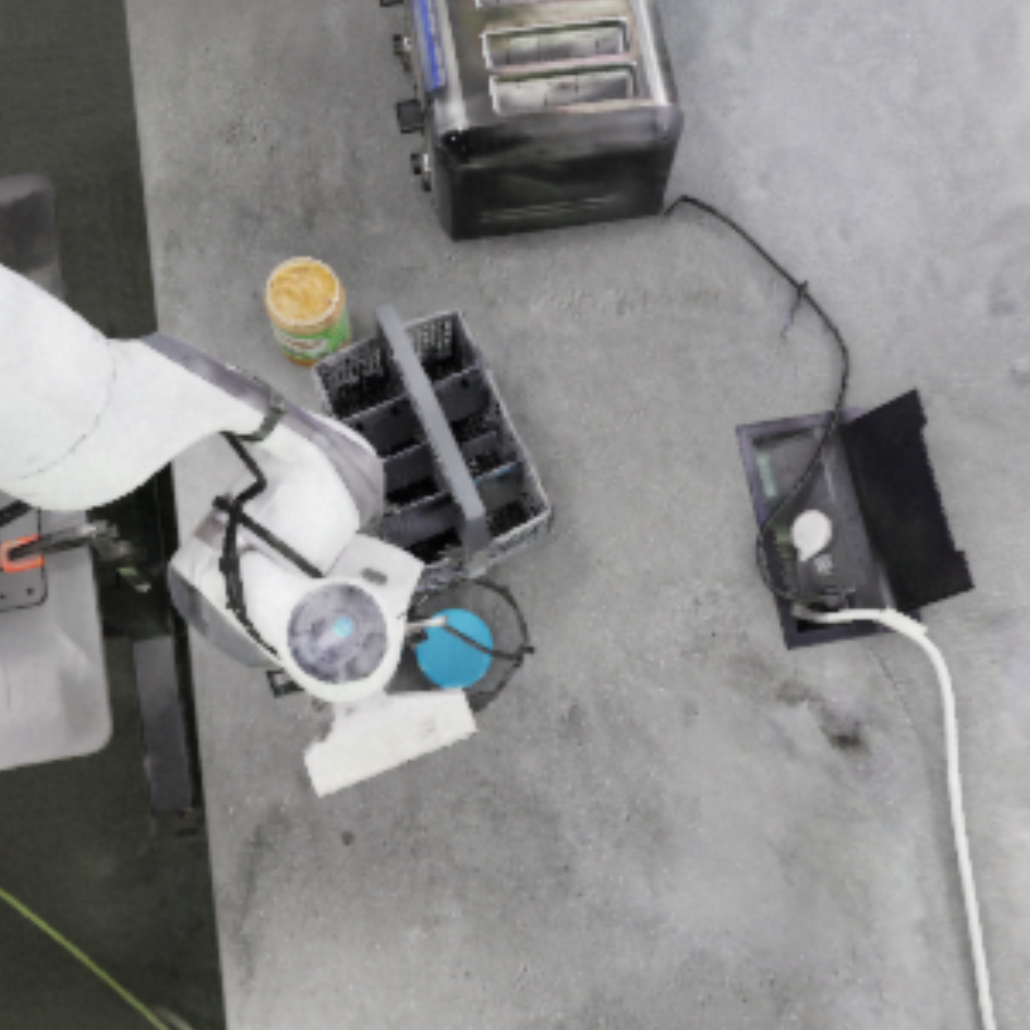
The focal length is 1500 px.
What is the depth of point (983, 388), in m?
1.536
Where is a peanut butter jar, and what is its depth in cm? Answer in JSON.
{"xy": [323, 326], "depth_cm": 141.5}
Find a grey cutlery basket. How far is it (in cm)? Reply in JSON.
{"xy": [460, 391], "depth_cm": 142.1}
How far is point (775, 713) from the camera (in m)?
1.418
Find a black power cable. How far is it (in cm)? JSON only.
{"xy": [833, 593], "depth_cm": 145.5}
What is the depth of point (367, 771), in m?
1.184
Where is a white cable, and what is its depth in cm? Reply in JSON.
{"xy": [980, 973], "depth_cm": 133.9}
